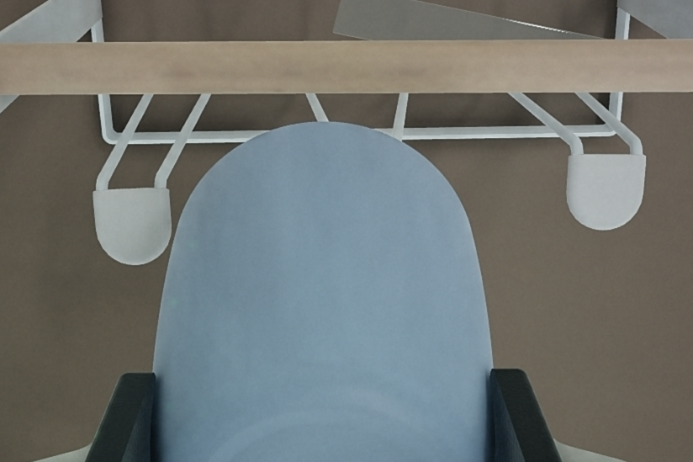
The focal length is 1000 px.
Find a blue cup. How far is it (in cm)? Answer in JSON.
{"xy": [384, 442], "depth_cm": 15.5}
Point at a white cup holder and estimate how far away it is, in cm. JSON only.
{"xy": [58, 64], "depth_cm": 26.7}
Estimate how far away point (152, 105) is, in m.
0.453
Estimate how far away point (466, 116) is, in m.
0.454
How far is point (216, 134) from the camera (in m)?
0.450
